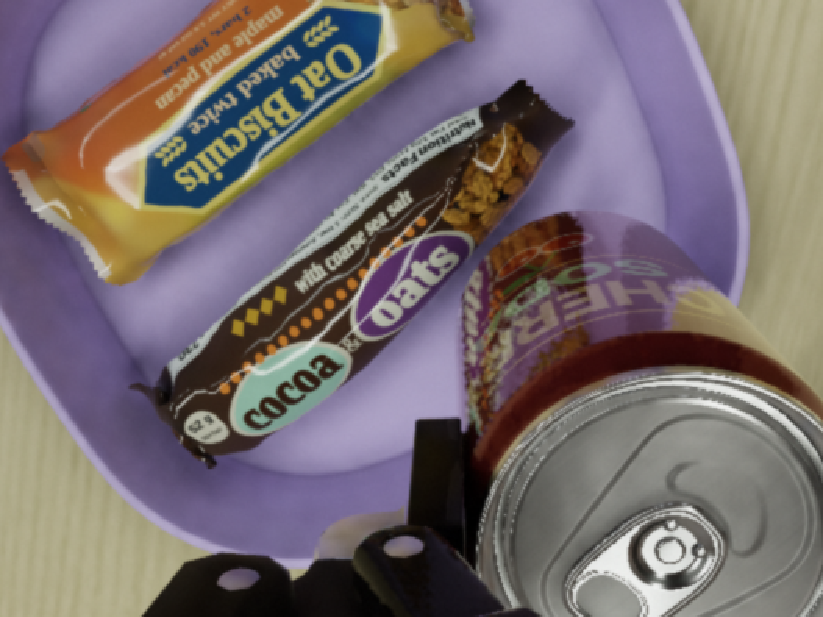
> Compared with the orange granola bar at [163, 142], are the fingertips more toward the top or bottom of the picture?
bottom
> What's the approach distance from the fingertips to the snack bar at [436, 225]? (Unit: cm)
8.4 centimetres
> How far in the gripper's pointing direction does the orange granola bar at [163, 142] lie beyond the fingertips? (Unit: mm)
92 millimetres
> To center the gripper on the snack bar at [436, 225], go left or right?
left
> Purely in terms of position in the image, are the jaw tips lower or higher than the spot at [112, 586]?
higher
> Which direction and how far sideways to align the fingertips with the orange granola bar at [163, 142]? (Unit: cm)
left by 9.9 centimetres
